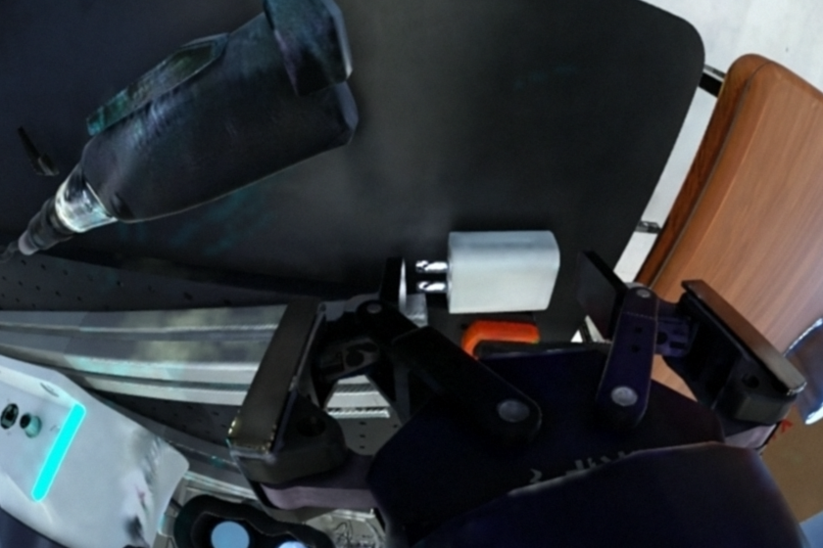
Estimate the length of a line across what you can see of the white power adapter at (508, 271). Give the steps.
True size ≈ 5.9 cm
Opposite edges: (424, 273), (558, 271)
Apparent size = √((558 - 424)² + (273 - 271)²) = 134 px
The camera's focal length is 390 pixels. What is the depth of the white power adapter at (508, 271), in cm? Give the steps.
Distance = focal length × true size / apparent size = 390 × 5.9 / 134 = 17.2 cm
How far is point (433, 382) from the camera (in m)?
0.085
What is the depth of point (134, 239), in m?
0.183
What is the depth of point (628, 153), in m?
0.153
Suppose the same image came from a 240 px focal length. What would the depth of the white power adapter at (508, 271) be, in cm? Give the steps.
Distance = focal length × true size / apparent size = 240 × 5.9 / 134 = 10.6 cm
